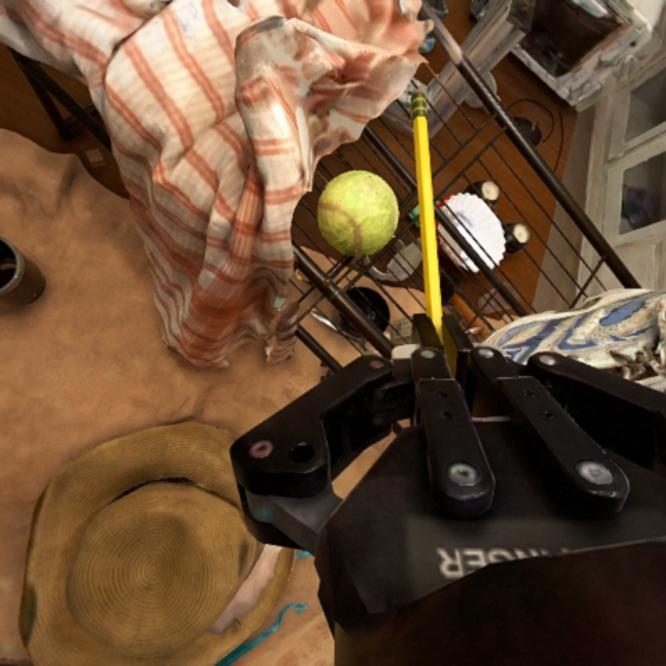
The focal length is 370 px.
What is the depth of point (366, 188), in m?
0.26
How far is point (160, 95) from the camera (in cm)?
25.3
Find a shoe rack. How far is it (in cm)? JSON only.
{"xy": [454, 54], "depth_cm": 38.3}
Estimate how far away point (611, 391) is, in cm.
10.4
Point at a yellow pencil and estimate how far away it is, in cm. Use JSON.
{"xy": [422, 169], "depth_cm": 17.6}
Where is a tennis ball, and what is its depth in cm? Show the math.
Position in the image: (346, 207)
Edges: (338, 174), (376, 250)
Size in pixels = √((376 - 338)² + (250 - 174)²) = 85 px
Physical size ≈ 6.2 cm
Depth = focal length · physical size / size in pixels = 370 · 6.2 / 85 = 27.0 cm
